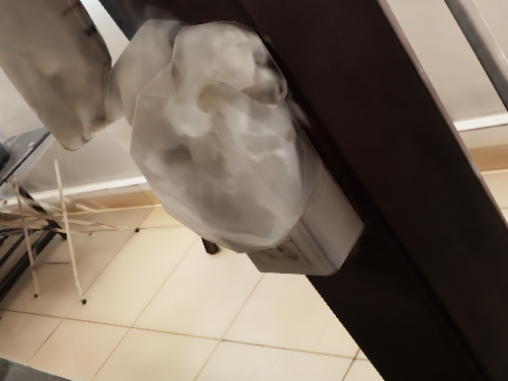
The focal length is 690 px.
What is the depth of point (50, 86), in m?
0.426
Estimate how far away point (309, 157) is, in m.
0.374
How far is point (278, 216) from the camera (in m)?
0.360
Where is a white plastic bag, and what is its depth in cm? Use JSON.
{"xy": [177, 118], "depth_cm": 34.7}
